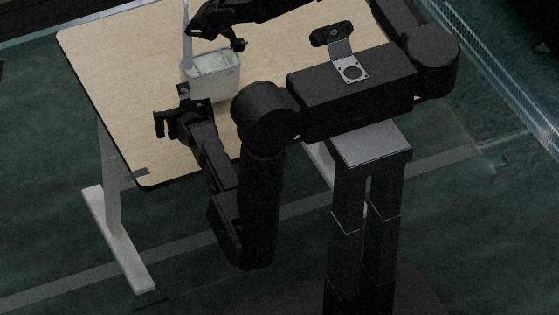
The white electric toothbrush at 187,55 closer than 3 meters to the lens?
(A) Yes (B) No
(B)
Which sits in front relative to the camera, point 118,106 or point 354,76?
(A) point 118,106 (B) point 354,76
(B)
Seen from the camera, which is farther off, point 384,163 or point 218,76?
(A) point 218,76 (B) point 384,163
(A)
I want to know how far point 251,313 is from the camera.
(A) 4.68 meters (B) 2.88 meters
(A)
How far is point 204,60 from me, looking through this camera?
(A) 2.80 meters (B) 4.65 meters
(B)
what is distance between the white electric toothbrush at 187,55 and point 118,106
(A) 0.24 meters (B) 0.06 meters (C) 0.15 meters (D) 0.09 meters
(A)
